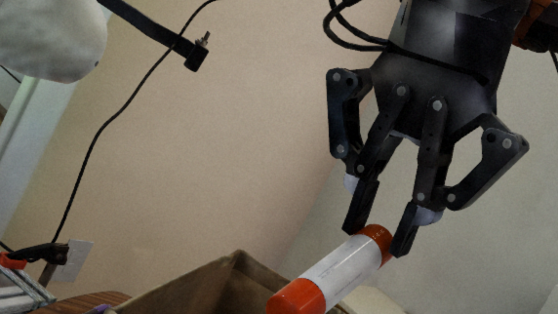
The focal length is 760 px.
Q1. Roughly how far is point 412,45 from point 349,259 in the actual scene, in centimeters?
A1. 13.6 centimetres

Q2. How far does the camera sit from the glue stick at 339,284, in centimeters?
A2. 45.2 centimetres

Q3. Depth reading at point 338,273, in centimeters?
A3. 45.4 centimetres

